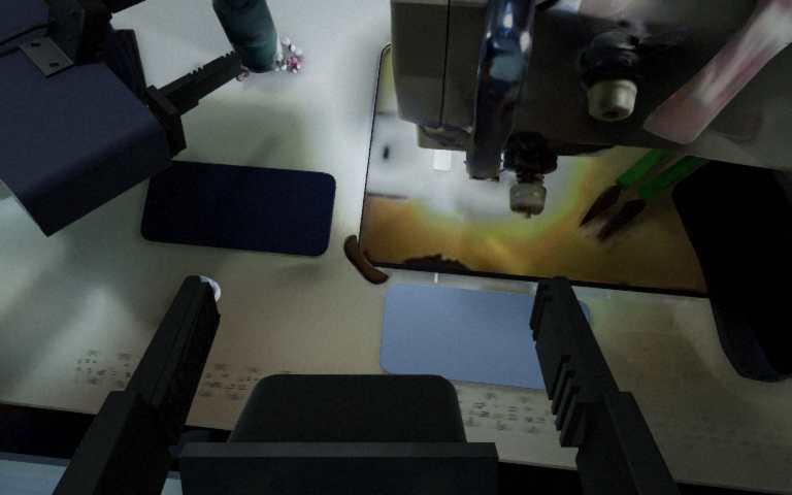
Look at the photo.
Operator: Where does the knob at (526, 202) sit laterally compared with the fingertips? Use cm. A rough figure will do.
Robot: 7 cm to the right, approximately.
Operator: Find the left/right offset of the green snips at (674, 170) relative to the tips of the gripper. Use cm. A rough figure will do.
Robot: 21 cm to the right.
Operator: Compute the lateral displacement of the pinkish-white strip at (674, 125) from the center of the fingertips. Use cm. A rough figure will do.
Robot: About 11 cm to the right, I think.
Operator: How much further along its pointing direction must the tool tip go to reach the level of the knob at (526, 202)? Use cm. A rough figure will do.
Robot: Approximately 13 cm.
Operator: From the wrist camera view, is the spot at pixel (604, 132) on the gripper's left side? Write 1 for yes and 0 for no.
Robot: 0
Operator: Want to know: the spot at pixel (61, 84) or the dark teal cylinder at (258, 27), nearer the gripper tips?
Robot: The spot at pixel (61, 84).
